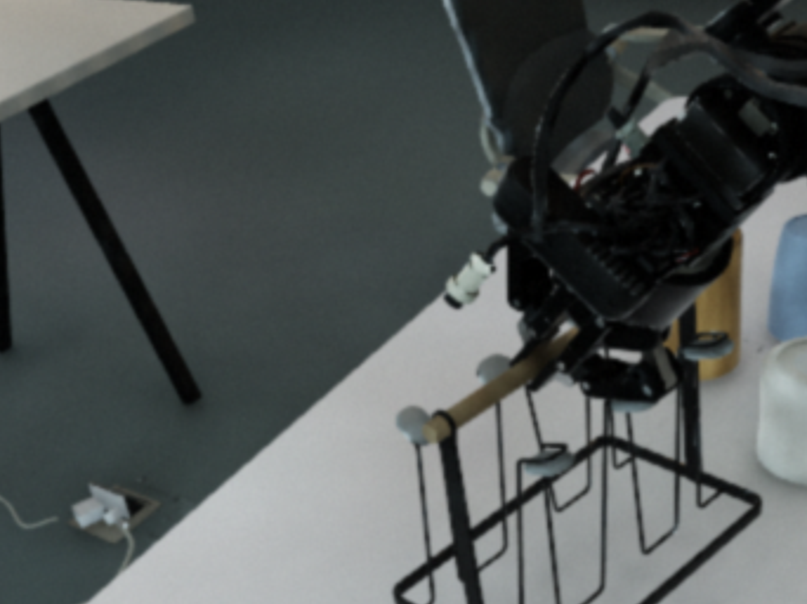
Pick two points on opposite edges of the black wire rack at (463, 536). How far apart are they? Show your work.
True size ≈ 19.3 cm
Edge pixels: (476, 370), (670, 593)
Apparent size = √((670 - 476)² + (593 - 370)²) = 296 px
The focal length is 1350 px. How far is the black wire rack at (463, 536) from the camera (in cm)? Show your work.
Depth = focal length × true size / apparent size = 1350 × 19.3 / 296 = 88.0 cm
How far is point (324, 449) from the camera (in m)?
1.221
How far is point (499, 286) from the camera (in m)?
1.428
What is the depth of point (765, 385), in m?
1.080
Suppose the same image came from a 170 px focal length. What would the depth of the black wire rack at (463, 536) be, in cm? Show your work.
Depth = focal length × true size / apparent size = 170 × 19.3 / 296 = 11.1 cm
